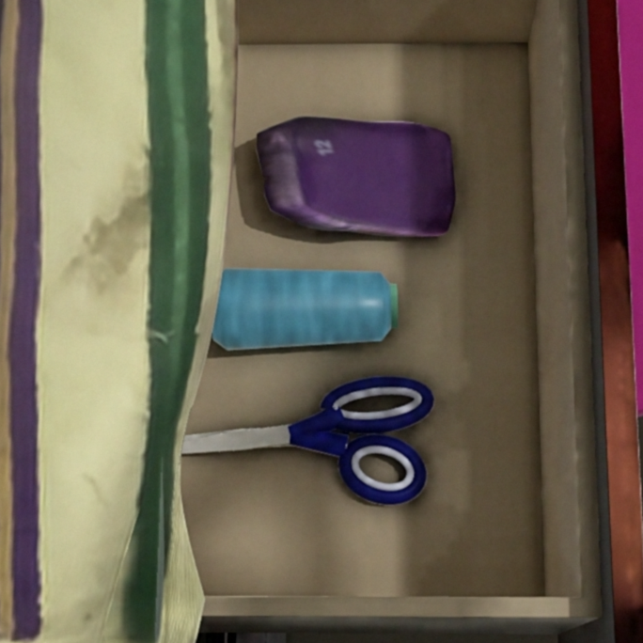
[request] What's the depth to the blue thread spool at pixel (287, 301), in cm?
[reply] 88.2
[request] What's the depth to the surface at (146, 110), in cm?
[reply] 66.6
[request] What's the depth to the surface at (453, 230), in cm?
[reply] 94.0
